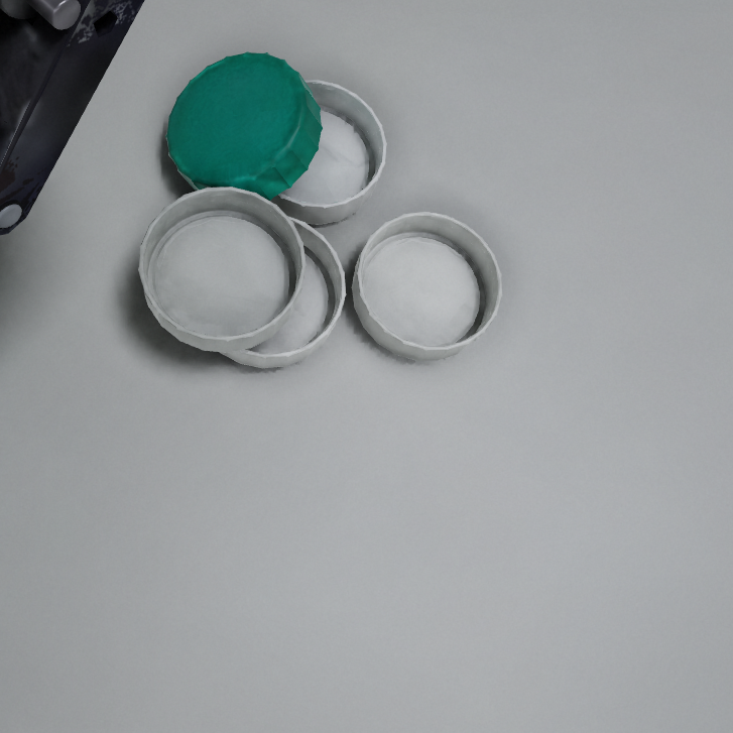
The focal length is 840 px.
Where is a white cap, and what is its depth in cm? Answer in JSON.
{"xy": [227, 240], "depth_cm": 21.6}
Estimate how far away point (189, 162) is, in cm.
22.0
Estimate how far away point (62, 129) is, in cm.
14.0
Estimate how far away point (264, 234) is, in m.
0.217
